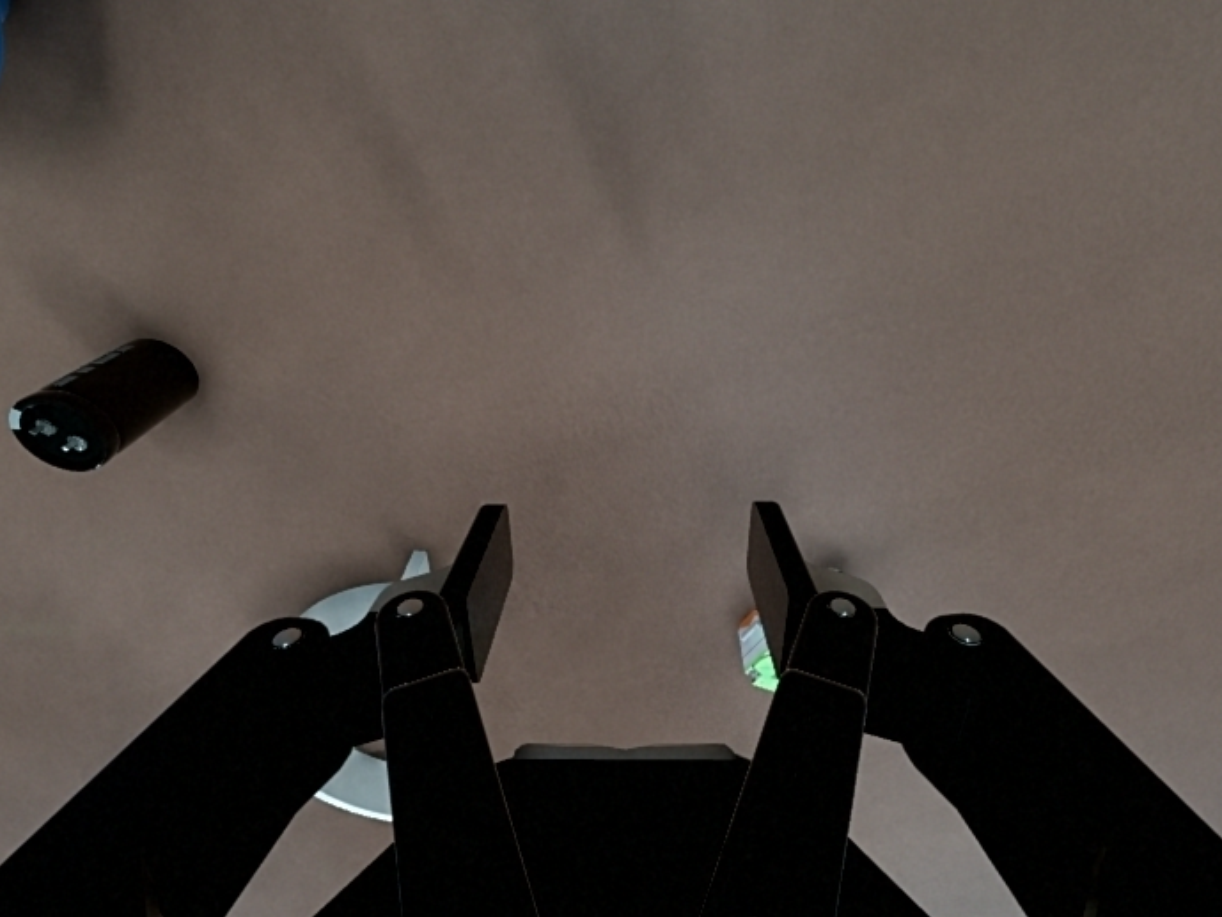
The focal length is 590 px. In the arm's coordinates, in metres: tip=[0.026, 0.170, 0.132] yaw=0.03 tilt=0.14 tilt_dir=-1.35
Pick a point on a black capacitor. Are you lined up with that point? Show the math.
Black capacitor: pixel (52, 419)
Spot straight below the gripper: (626, 380)
Gap right in the image ≈ -0.174 m
Gap up in the image ≈ 0.011 m, after correcting for the viewing angle (in raw pixels, the point is below the landing spot)
Image right, in the arm's axes = (cos(yaw), sin(yaw)) = (cos(0.03), sin(0.03)) = (1.000, 0.030)
Image up, in the arm's axes = (-sin(yaw), cos(yaw)) = (-0.030, 1.000)
Move = gap right × image right + gap up × image up = -0.174 × (1.000, 0.030) + 0.011 × (-0.030, 1.000) = (-0.174, 0.006) m
Goal = tip + move = (0.026, 0.170) + (-0.174, 0.006) = (-0.148, 0.176) m
Distance to move = √((-0.174)² + 0.006²) = 0.174 m
Lined up (within 0.02 m)? 0.174 ≥ 0.02, so no
